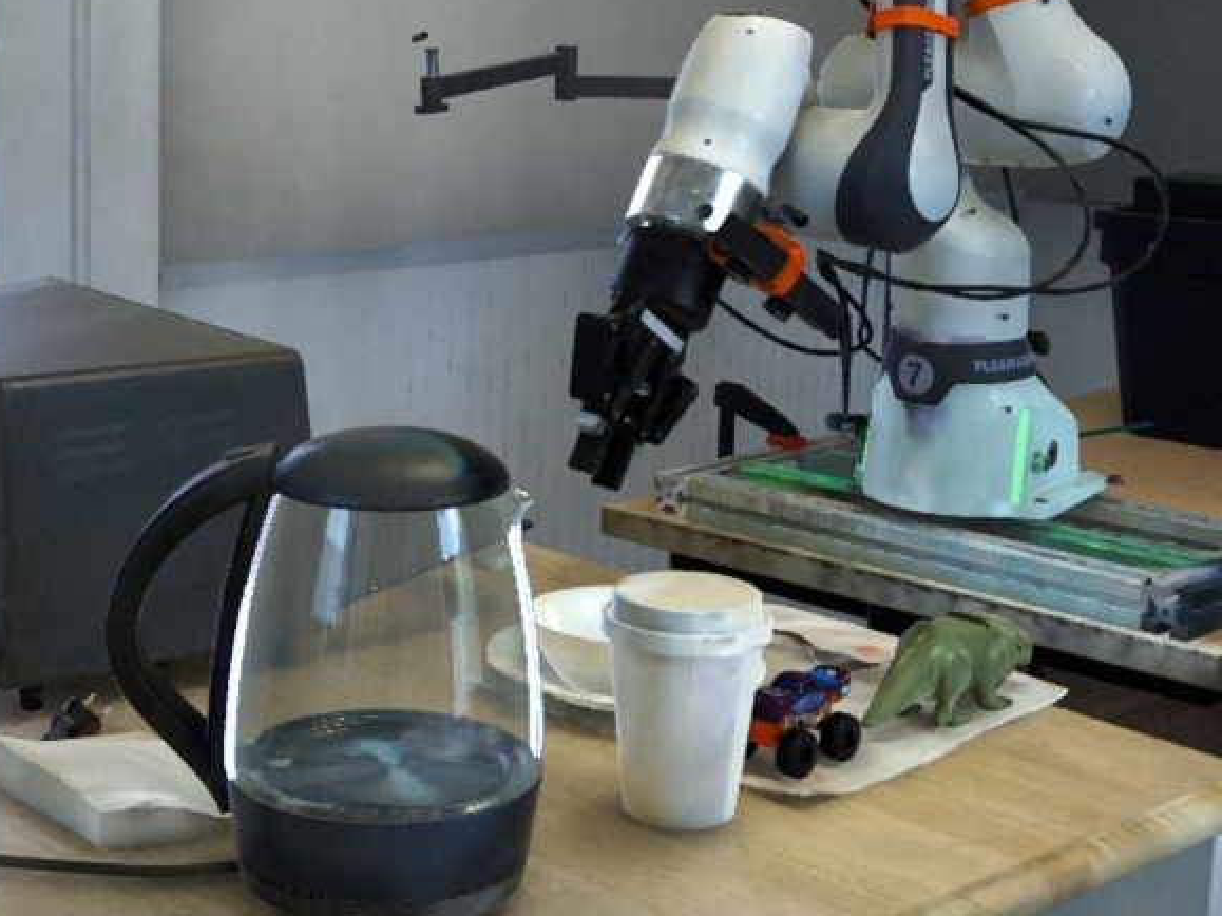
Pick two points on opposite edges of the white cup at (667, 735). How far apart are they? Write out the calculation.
Physical size ≈ 6.8 cm
Edges: (616, 733), (747, 740)
Size in the image = √((747 - 616)² + (740 - 733)²) = 131 px
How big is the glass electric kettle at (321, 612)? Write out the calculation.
Physical size ≈ 21.4 cm
Edges: (312, 439), (336, 900)
Size in the image = √((336 - 312)² + (900 - 439)²) = 462 px
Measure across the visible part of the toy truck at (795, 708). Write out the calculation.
Physical size ≈ 5.9 cm
Edges: (789, 671), (808, 776)
Size in the image = √((808 - 789)² + (776 - 671)²) = 107 px
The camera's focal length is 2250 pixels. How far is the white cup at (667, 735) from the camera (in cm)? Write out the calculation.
Depth = focal length · physical size / size in the image = 2250 · 6.8 / 131 = 116.8 cm
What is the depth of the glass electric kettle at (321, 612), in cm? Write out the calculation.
Depth = focal length · physical size / size in the image = 2250 · 21.4 / 462 = 104.2 cm
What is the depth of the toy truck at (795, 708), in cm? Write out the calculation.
Depth = focal length · physical size / size in the image = 2250 · 5.9 / 107 = 124.1 cm
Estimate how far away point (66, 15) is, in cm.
301.7
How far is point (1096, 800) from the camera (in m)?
1.228
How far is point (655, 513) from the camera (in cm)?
202.7
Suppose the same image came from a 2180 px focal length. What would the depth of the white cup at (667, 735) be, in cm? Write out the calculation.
Depth = focal length · physical size / size in the image = 2180 · 6.8 / 131 = 113.2 cm
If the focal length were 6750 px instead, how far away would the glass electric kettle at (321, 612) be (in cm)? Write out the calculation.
Depth = focal length · physical size / size in the image = 6750 · 21.4 / 462 = 312.7 cm
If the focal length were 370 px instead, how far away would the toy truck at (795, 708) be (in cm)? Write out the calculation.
Depth = focal length · physical size / size in the image = 370 · 5.9 / 107 = 20.4 cm
